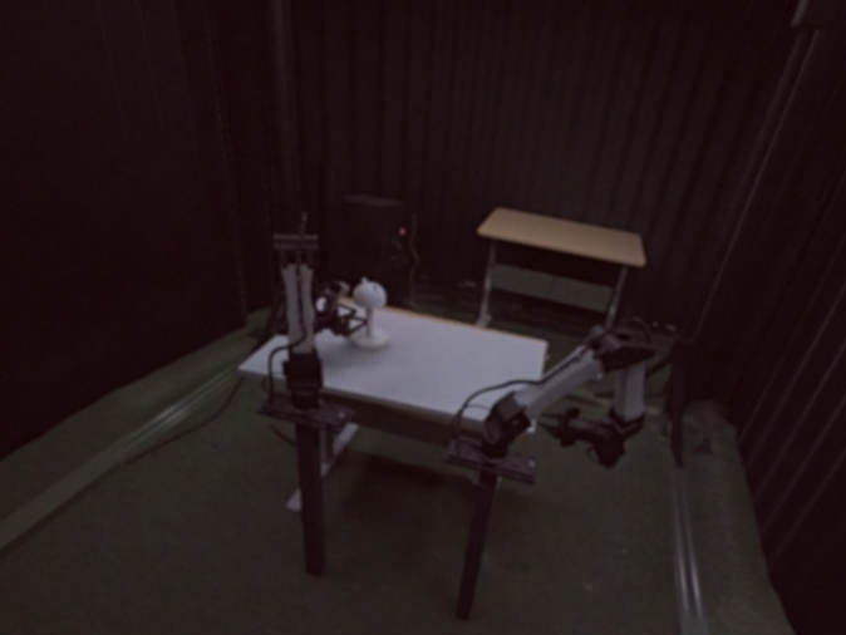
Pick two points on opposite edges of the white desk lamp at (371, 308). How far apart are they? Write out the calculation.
Real size ≈ 20.6 cm
Edges: (365, 351), (376, 283)
Size in the image = √((376 − 365)² + (351 − 283)²) = 69 px
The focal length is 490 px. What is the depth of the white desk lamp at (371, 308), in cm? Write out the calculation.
Distance = focal length × real size ÷ size in the image = 490 × 20.6 ÷ 69 = 146.3 cm
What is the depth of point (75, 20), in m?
1.56
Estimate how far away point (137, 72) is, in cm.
177.1
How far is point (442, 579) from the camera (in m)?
1.52
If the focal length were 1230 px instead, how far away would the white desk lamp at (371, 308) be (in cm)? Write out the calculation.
Distance = focal length × real size ÷ size in the image = 1230 × 20.6 ÷ 69 = 367.2 cm
